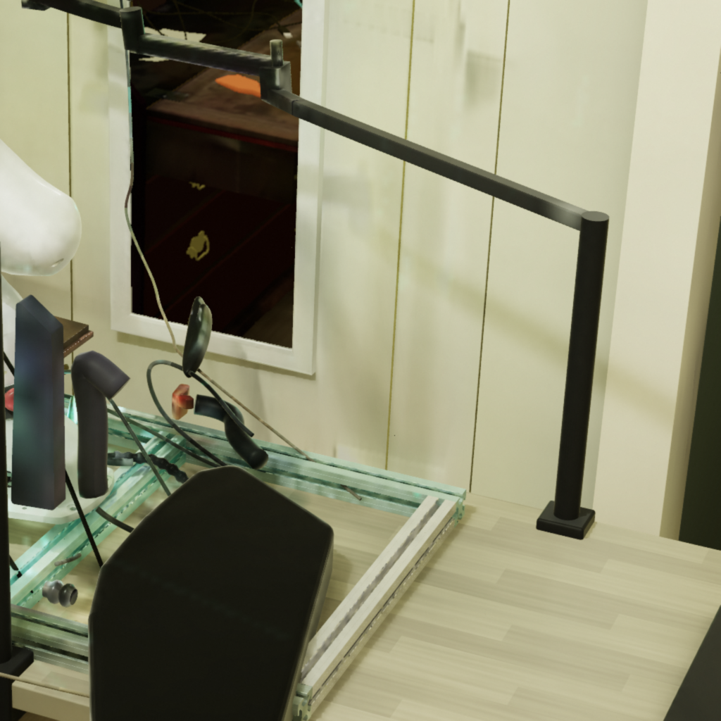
Compute the depth of the black elongated case at (260,562) in camera coordinates.
A: 5.80 m
B: 1.52 m
C: 2.38 m
D: 3.72 m
C
Give me the range from the camera to the spot at pixel (427,482).
A: 5.39 m
B: 2.63 m
B
Judging from the image, how far is the black elongated case at (260,562) from the spot at pixel (612,707)?
A: 0.76 m
B: 0.42 m
C: 2.57 m
D: 1.40 m
B
